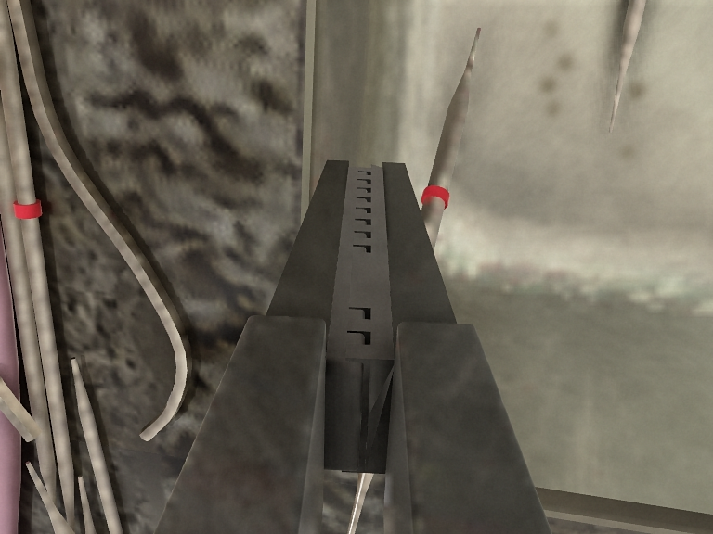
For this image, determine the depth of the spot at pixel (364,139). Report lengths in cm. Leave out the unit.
20.1
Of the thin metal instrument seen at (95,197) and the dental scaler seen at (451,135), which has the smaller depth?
thin metal instrument
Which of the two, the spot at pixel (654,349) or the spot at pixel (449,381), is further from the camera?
spot at pixel (654,349)
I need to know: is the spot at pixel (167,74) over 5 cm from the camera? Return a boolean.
True
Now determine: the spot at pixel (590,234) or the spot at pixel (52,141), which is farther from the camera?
spot at pixel (590,234)
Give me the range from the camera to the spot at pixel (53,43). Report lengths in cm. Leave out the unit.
11.2
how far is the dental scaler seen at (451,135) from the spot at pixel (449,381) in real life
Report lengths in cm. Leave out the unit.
13.6
